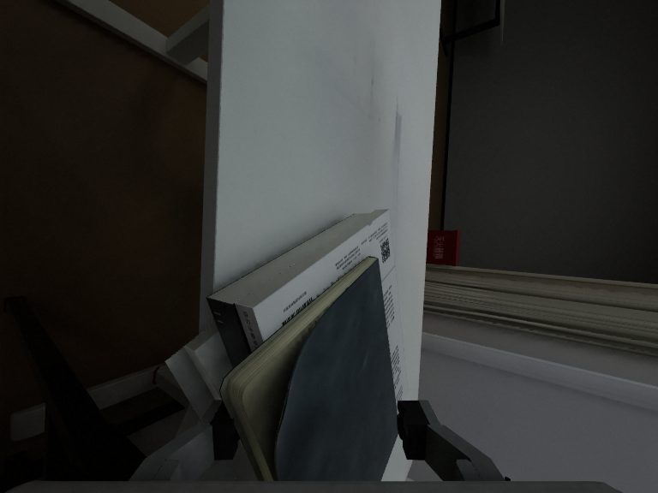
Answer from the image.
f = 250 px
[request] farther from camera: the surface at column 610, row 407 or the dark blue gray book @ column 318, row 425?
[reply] Depth comparison of the surface at column 610, row 407 and the dark blue gray book @ column 318, row 425: the farther is the surface at column 610, row 407.
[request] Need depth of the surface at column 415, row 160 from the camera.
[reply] The camera depth at the surface at column 415, row 160 is 506 millimeters.
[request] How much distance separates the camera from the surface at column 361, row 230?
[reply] The surface at column 361, row 230 lies at roughly 215 millimeters from the camera.
